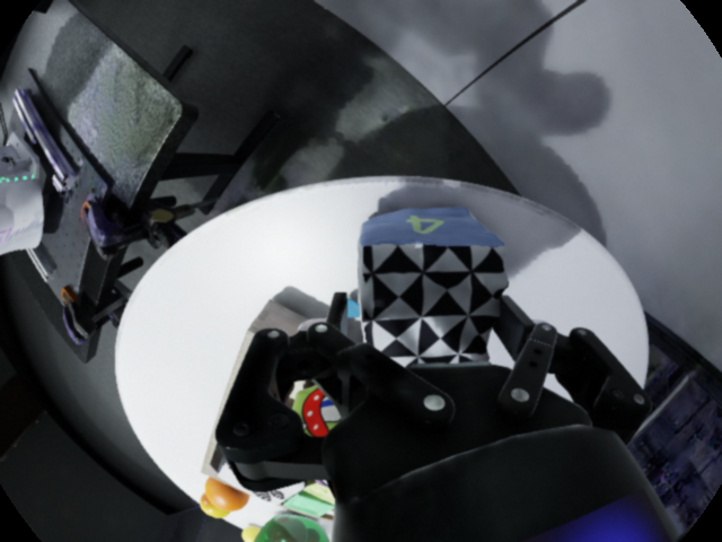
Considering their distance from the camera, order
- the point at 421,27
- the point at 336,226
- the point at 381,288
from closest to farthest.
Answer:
the point at 381,288 < the point at 336,226 < the point at 421,27

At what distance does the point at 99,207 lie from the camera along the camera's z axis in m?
0.26

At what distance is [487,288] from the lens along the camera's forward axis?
0.464ft

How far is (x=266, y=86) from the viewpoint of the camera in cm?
107.7

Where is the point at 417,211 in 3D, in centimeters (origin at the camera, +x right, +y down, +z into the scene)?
(3.9, -4.1, 19.2)

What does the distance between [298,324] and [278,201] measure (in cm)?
10.0

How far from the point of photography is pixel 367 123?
1.13 meters

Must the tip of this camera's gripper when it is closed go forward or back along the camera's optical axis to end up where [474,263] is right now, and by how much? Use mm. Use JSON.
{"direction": "back", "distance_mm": 31}

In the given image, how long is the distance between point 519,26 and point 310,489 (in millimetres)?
825

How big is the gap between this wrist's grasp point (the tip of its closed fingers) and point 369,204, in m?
0.08

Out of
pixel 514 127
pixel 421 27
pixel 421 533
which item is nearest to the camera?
pixel 421 533

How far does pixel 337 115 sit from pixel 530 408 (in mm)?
1281

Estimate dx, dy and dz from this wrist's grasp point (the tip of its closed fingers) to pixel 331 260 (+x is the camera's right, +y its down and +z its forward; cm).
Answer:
(-5.9, -2.6, 5.8)

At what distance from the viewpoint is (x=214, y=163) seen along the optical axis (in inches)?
36.31

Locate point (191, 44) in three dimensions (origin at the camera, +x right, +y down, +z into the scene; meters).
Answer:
(-0.876, -1.167, 0.979)

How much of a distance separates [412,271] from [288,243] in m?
0.12

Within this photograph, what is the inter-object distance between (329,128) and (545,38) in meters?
0.95

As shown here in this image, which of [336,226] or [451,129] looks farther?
[451,129]

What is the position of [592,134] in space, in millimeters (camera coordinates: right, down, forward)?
(516, -303, 445)

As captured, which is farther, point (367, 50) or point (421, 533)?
point (367, 50)

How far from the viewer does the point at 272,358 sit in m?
0.09

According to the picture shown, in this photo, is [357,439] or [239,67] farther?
[239,67]

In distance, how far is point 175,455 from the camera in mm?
362

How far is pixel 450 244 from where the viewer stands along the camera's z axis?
14.0cm

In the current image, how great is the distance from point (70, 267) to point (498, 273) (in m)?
0.59

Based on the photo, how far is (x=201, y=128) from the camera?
3.756ft

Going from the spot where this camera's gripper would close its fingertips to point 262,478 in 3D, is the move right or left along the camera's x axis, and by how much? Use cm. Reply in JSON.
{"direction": "left", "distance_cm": 6.3}
